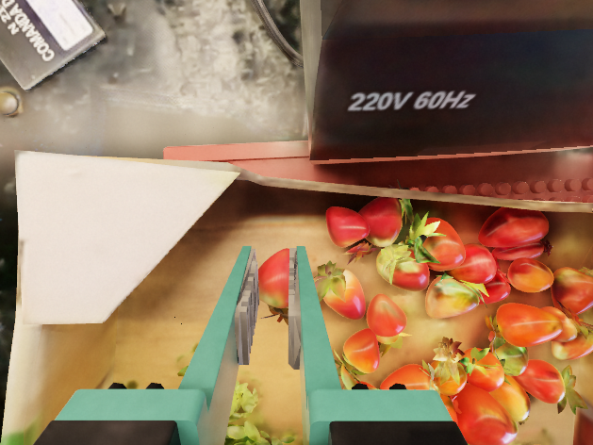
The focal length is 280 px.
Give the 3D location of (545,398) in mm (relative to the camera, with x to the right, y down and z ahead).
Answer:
(152, 107, 184)

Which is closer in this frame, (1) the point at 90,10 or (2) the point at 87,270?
(2) the point at 87,270

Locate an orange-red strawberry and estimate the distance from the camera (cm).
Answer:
(367, 357), 17.2 cm

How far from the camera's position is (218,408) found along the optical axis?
0.070 meters

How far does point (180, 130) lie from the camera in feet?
0.605

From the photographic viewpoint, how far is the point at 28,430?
4.72 inches

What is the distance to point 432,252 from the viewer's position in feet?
0.543

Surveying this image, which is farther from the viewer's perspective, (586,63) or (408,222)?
(408,222)

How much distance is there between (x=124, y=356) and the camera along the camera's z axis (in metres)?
0.183

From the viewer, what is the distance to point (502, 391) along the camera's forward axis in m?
0.188

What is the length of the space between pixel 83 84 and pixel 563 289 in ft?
1.121

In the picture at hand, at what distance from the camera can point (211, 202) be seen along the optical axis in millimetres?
112

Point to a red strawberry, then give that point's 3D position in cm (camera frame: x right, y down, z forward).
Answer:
(392, 324), at (5.6, 5.9, 17.1)

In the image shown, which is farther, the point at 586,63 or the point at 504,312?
the point at 504,312

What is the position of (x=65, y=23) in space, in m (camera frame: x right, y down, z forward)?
(-0.152, -0.132, 0.170)

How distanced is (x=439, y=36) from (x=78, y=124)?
0.700 feet

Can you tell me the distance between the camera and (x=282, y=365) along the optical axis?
0.630ft

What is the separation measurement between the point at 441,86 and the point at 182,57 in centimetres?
16.5

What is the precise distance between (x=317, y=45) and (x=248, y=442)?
0.715 ft
